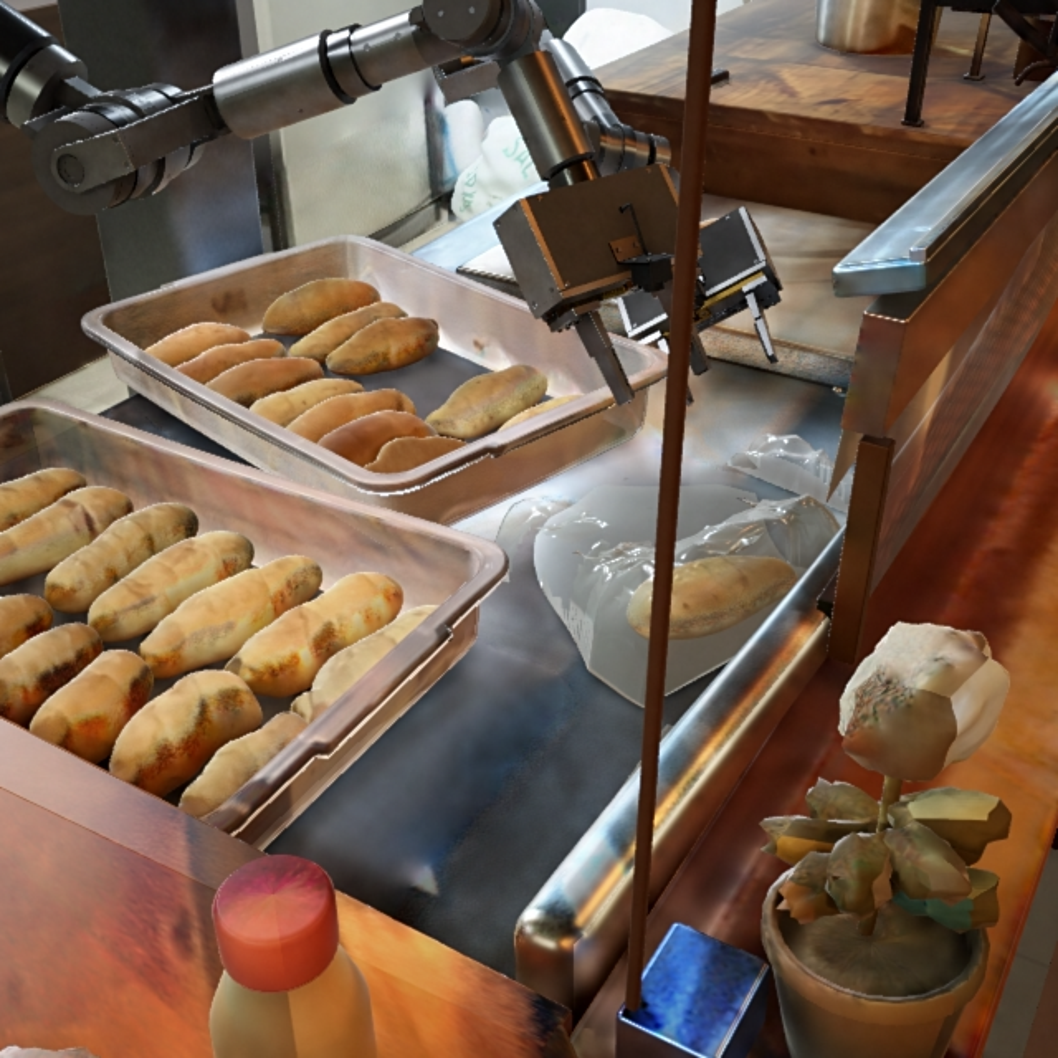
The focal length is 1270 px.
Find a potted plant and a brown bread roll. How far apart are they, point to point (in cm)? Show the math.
Potted plant: at (916, 921), depth ~ 48.0 cm
Brown bread roll: at (395, 341), depth ~ 131.1 cm
Difference across the image ~ 44.6 cm
Depth difference = 131.1 - 48.0 = 83.1 cm
Straight-line distance = sqrt(difference across the image**2 + depth difference**2) = sqrt(44.6**2 + 83.1**2) = 94.3 cm
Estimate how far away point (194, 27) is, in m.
1.350
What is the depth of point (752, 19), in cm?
222.3
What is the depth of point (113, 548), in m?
0.977
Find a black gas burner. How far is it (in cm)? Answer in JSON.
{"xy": [1015, 12], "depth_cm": 150.2}
